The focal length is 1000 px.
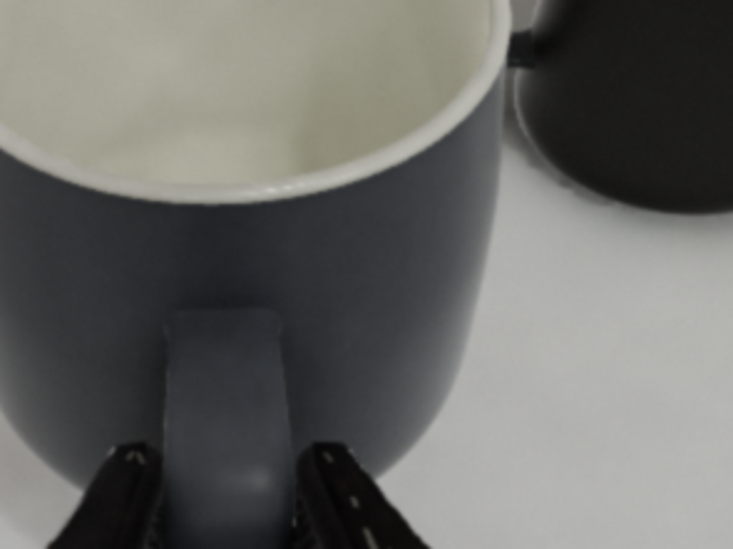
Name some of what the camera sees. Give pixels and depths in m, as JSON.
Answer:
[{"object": "dark grey mug", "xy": [204, 38], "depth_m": 0.192}]

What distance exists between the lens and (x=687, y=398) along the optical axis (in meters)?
0.273

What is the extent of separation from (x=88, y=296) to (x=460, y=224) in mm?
51

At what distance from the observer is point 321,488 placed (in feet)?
0.348

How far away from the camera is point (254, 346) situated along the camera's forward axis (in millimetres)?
120

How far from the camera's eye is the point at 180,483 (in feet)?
0.356

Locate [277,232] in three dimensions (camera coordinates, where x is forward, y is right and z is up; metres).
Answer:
(0.117, -0.011, 0.005)

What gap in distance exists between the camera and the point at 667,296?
296 mm

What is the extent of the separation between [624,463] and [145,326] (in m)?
0.165

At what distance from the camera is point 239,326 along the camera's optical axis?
122mm

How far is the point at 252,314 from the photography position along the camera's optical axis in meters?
0.124

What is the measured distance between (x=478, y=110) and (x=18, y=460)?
16.5cm

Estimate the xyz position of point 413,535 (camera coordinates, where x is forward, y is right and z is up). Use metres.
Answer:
(0.097, 0.004, -0.025)

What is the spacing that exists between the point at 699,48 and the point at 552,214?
0.204 feet

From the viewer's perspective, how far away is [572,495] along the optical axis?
251mm
